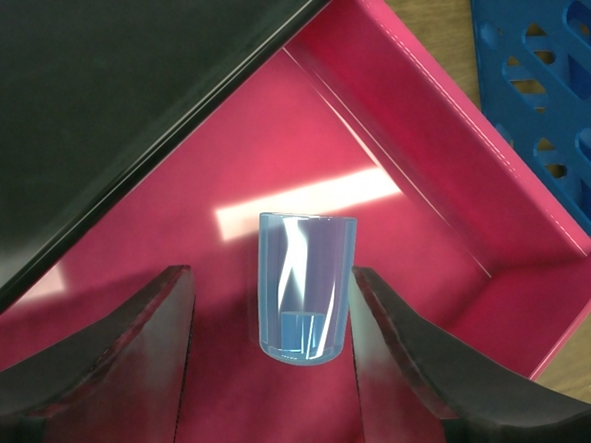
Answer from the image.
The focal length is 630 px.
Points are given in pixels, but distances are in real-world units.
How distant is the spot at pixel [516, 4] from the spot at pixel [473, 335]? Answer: About 196 mm.
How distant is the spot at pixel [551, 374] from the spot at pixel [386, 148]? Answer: About 227 mm.
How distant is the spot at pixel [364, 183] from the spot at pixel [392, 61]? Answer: About 37 mm.
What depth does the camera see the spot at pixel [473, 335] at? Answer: About 165 mm.
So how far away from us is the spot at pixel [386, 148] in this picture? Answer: About 174 mm.
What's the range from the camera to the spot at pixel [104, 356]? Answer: About 89 mm.
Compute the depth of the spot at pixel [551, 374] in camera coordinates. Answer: About 342 mm.
